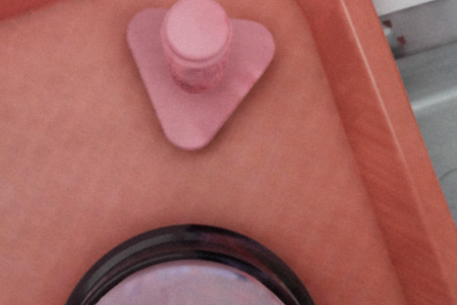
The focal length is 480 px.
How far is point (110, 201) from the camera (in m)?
0.165
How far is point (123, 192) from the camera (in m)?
0.165
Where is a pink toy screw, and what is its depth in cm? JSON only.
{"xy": [194, 83], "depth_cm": 13.9}
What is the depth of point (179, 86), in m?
0.152
